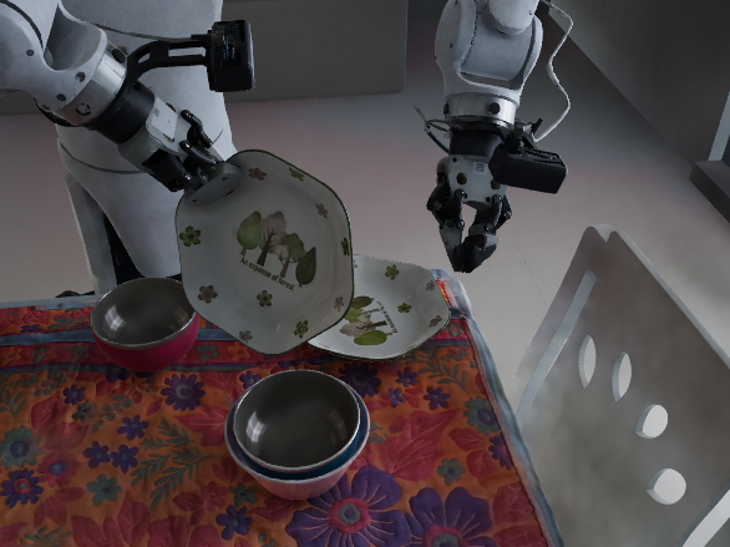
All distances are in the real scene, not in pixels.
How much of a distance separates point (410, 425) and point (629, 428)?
0.229 metres

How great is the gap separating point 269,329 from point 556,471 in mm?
409

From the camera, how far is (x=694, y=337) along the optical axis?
2.306 feet

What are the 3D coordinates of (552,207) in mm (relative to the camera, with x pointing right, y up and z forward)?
(631, 222, 2553)

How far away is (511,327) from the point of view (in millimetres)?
2081

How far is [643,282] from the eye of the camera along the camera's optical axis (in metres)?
0.780

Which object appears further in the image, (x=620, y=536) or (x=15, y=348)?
(x=15, y=348)

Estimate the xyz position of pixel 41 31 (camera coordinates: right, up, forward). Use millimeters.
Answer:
(-242, 181, 567)

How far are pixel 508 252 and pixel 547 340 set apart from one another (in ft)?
4.690

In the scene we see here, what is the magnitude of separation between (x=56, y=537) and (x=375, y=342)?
0.402m

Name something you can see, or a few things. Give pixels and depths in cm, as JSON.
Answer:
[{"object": "white hexagonal bowl", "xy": [270, 228], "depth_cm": 75.2}]

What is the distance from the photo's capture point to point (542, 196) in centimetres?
260.8

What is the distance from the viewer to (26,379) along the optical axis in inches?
34.21

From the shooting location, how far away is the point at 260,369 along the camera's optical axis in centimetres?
88.3

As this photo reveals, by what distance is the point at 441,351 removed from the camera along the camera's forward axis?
906mm

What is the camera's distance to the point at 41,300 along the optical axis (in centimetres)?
99.4

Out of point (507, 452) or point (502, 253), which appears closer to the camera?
point (507, 452)

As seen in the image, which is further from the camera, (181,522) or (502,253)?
(502,253)
